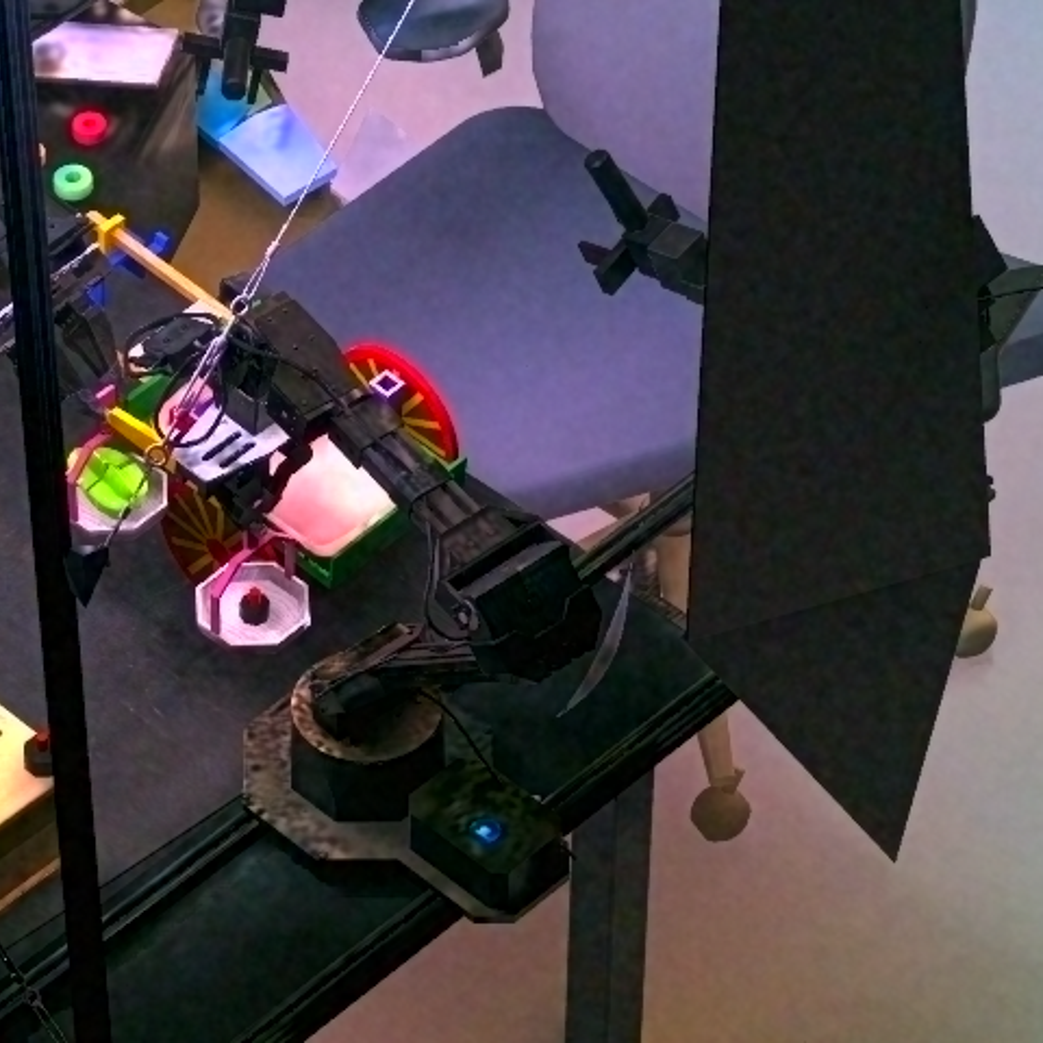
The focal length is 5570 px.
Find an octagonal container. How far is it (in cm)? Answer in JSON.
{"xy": [211, 616], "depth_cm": 453.4}
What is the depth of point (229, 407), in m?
4.403
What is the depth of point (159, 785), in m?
4.596
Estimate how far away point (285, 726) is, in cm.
460.0
